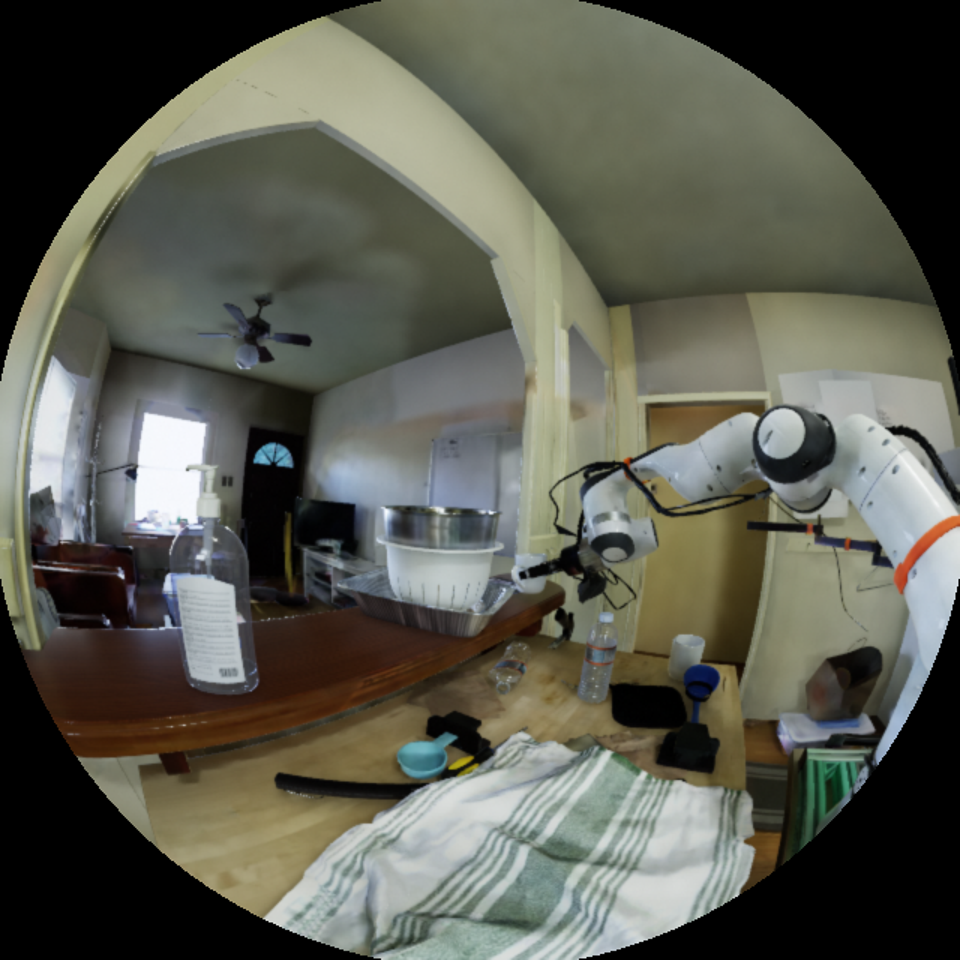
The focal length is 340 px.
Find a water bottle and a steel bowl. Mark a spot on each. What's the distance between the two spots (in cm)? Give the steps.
Water bottle: at (600, 636), depth ≈ 57.3 cm
Steel bowl: at (405, 531), depth ≈ 59.1 cm
Offset across the image ≈ 42.1 cm
Depth offset = 59.1 − 57.3 = 1.8 cm
Straight-line distance = √(offset across the image² + depth offset²) = √(42.1² + 1.8²) = 42.1 cm
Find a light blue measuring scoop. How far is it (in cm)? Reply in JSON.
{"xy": [423, 768], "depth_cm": 36.4}
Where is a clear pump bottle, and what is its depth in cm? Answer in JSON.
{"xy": [213, 662], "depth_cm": 25.0}
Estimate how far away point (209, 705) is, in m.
0.225
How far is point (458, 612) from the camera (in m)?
0.548
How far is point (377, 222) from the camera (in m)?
1.399
